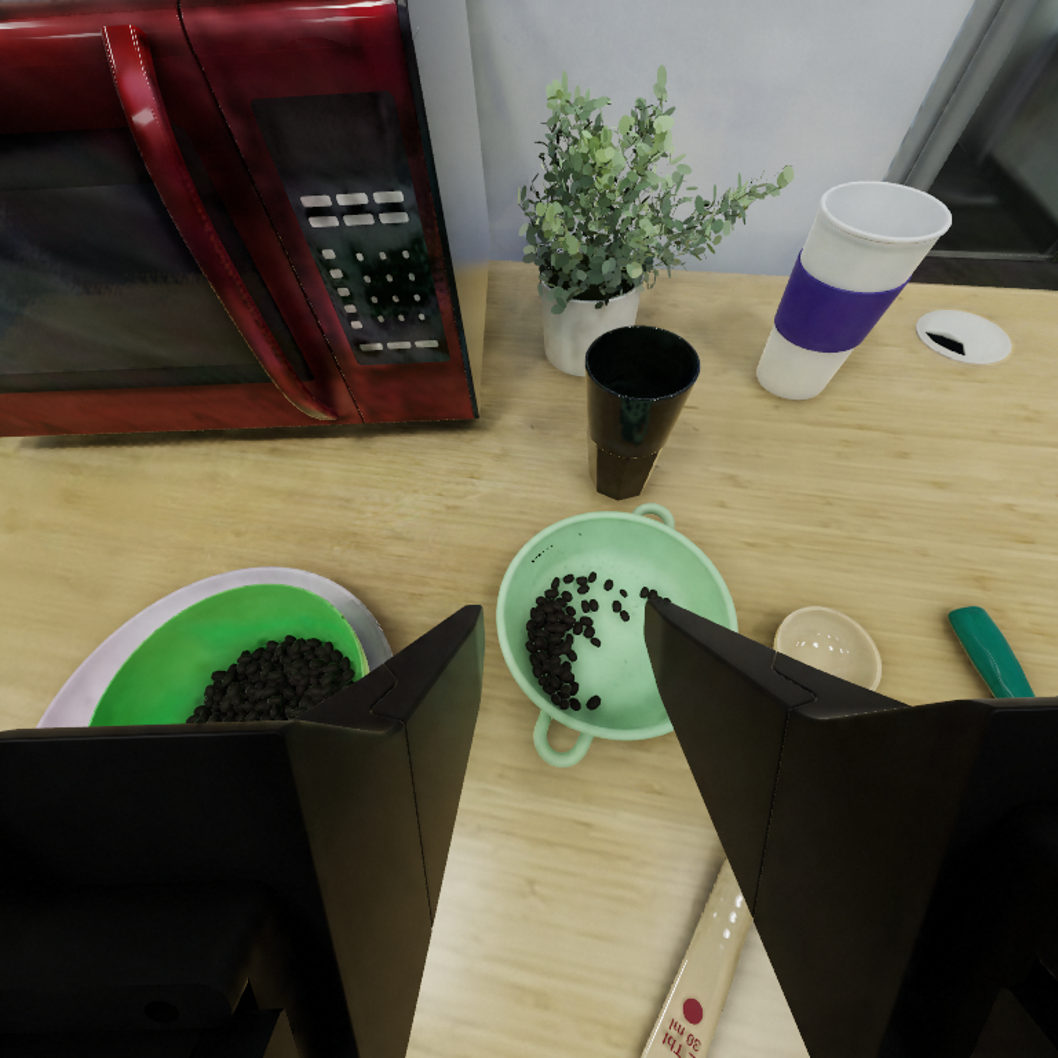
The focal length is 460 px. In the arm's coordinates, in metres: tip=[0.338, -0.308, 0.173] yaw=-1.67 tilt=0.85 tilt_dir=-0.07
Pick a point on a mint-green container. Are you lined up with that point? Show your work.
Mint-green container: pixel (638, 701)
Where the gripper would land if it went straight down: (555, 742)
Offset right in the picture: about 0.058 m
Offset up in the picture: about 0.024 m
Picture right, in the arm's axes = (cos(yaw), sin(yaw)) = (cos(-1.67), sin(-1.67)) = (-0.099, -0.995)
Picture up, in the arm's axes = (-sin(yaw), cos(yaw)) = (0.995, -0.099)
Move = offset right * picture right + offset up * picture up = 0.058 * (-0.099, -0.995) + 0.024 * (0.995, -0.099) = (0.018, -0.060) m
Target = tip + move = (0.338, -0.308) + (0.018, -0.060) = (0.356, -0.368) m
Length of the move = sqrt(0.018^2 + (-0.060)^2) = 0.063 m
Lined up (within 0.02 m)? 0.063 >= 0.02, so no
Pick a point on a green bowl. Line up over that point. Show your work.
Green bowl: pixel (262, 609)
Where the gripper would land if it went straight down: (555, 742)
Offset right in the picture: about -0.200 m
Offset up in the picture: about 0.086 m
Picture right, in the arm's axes = (cos(yaw), sin(yaw)) = (cos(-1.67), sin(-1.67)) = (-0.099, -0.995)
Picture up, in the arm's axes = (-sin(yaw), cos(yaw)) = (0.995, -0.099)
Move = offset right * picture right + offset up * picture up = -0.200 * (-0.099, -0.995) + 0.086 * (0.995, -0.099) = (0.105, 0.190) m
Target = tip + move = (0.338, -0.308) + (0.105, 0.190) = (0.443, -0.118) m
Length of the move = sqrt(0.105^2 + 0.190^2) = 0.217 m
Already lined up (within 0.02 m)? 0.217 >= 0.02, so no
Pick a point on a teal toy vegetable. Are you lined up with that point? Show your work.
Teal toy vegetable: pixel (977, 637)
Where the gripper would land if it went straight down: (555, 742)
Offset right in the picture: about 0.295 m
Offset up in the picture: about 0.056 m
Picture right, in the arm's axes = (cos(yaw), sin(yaw)) = (cos(-1.67), sin(-1.67)) = (-0.099, -0.995)
Picture up, in the arm's axes = (-sin(yaw), cos(yaw)) = (0.995, -0.099)
Move = offset right * picture right + offset up * picture up = 0.295 * (-0.099, -0.995) + 0.056 * (0.995, -0.099) = (0.027, -0.299) m
Target = tip + move = (0.338, -0.308) + (0.027, -0.299) = (0.365, -0.607) m
Length of the move = sqrt(0.027^2 + (-0.299)^2) = 0.300 m
Lined up (within 0.02 m)? 0.300 >= 0.02, so no
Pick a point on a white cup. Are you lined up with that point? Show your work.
White cup: pixel (879, 237)
Where the gripper would land if it went straight down: (555, 742)
Offset right in the picture: about 0.242 m
Offset up in the picture: about 0.300 m
Picture right, in the arm's axes = (cos(yaw), sin(yaw)) = (cos(-1.67), sin(-1.67)) = (-0.099, -0.995)
Picture up, in the arm's axes = (-sin(yaw), cos(yaw)) = (0.995, -0.099)
Move = offset right * picture right + offset up * picture up = 0.242 * (-0.099, -0.995) + 0.300 * (0.995, -0.099) = (0.275, -0.270) m
Target = tip + move = (0.338, -0.308) + (0.275, -0.270) = (0.613, -0.578) m
Length of the move = sqrt(0.275^2 + (-0.270)^2) = 0.385 m
Lined up (within 0.02 m)? 0.385 >= 0.02, so no
